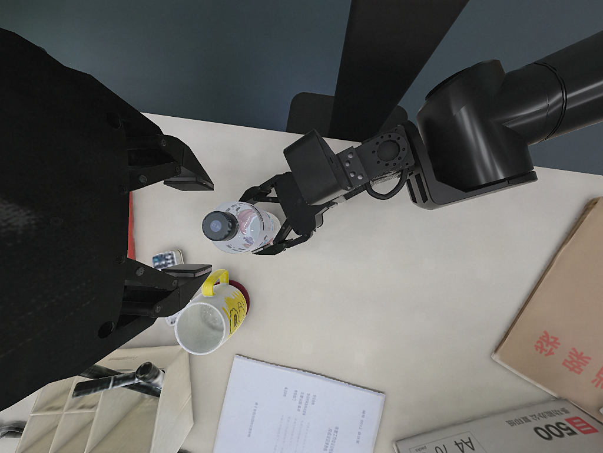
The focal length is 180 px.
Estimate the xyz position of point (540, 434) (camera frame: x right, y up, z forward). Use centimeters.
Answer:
(39.1, -33.9, 30.0)

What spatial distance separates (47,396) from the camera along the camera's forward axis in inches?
12.80

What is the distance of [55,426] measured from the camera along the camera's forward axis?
331mm

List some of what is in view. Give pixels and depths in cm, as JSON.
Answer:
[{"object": "black cylinder", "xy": [105, 384], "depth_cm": 28.8}, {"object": "black marker", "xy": [153, 371], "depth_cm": 29.4}, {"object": "white mug", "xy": [192, 330], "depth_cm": 32.1}]

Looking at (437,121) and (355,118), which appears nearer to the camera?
(437,121)

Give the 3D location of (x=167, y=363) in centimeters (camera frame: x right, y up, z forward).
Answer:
(-24.1, -24.6, 32.9)

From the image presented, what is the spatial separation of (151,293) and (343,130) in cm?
63.9

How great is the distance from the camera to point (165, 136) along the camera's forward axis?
9.8 centimetres

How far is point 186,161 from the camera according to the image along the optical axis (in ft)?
0.380

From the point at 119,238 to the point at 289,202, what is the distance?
188 mm

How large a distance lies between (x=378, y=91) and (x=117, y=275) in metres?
0.535

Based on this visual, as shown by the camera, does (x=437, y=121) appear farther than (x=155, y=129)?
Yes

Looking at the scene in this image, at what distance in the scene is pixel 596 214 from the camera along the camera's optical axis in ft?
1.087

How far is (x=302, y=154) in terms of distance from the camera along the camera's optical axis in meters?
0.129

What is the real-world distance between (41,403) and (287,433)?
0.435m

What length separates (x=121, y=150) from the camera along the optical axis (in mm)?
65

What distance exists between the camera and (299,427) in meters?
0.360

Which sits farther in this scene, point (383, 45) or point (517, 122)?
point (383, 45)
